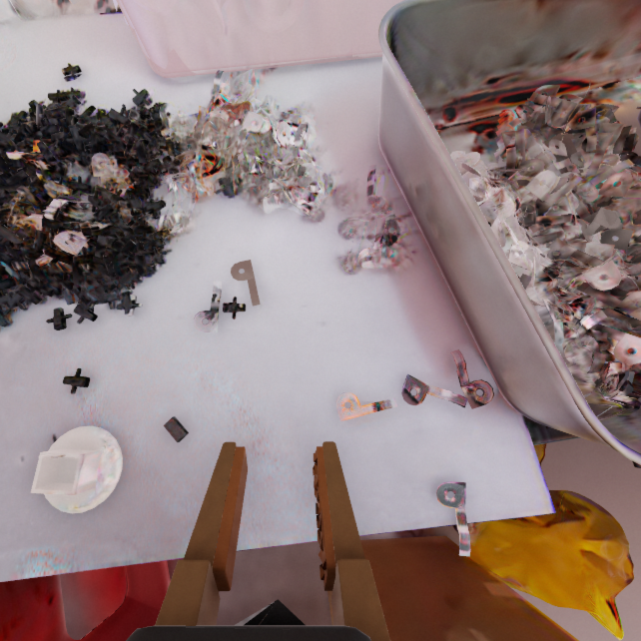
Left or right: where is the spot at x=178, y=182 relative to the jaws?
Answer:
I'd say left.
To get the tool pointing straight at the spot at x=621, y=168, which way do I go and by how much in millimetres?
Answer:
Approximately 166 mm to the right and 84 mm up.
In image space from the wrist cam, does the gripper go up or down toward the spot at x=178, y=182?
Answer:
Go up to aim at the spot at x=178, y=182.
Robot, how far forward along the approach axis is the spot at x=178, y=182 from your fingertips in millimetres?
Answer:
108 mm more.
How far must the end effector move forward until its tips are level with the spot at x=621, y=168 in millimetres?
Answer:
Estimated 102 mm.
